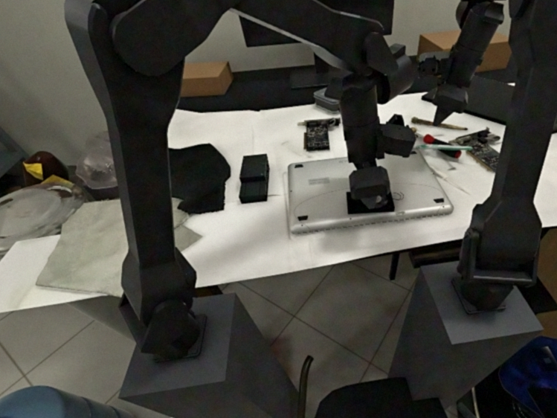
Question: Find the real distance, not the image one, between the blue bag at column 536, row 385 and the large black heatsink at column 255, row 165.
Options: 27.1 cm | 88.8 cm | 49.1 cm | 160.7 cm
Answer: 88.8 cm

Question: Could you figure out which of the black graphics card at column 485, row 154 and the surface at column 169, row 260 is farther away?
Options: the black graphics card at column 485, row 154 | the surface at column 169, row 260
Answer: the black graphics card at column 485, row 154

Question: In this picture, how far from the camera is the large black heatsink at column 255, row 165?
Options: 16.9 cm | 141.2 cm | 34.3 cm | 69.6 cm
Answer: 69.6 cm

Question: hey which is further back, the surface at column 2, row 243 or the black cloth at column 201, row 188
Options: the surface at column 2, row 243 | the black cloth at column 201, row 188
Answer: the surface at column 2, row 243

